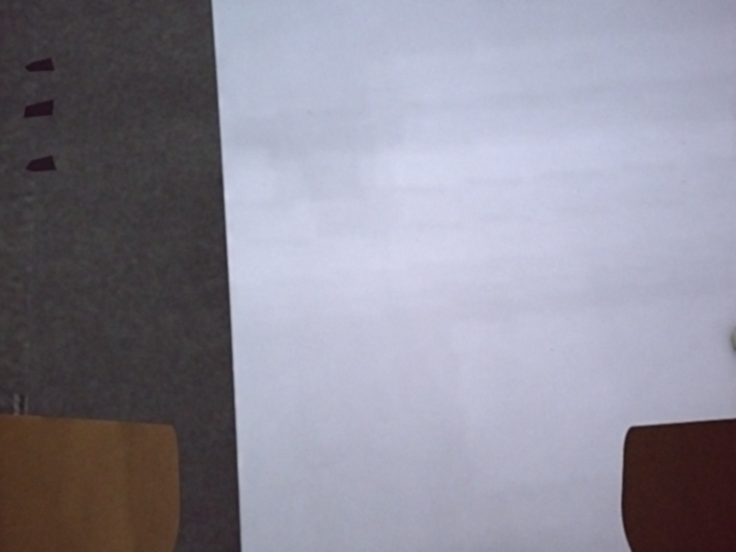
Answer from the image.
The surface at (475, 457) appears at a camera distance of 356 mm.
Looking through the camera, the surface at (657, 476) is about 83 mm away.
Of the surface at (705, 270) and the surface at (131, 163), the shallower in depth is the surface at (705, 270).
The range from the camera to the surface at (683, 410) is 363 mm.
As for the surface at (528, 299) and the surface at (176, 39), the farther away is the surface at (176, 39).
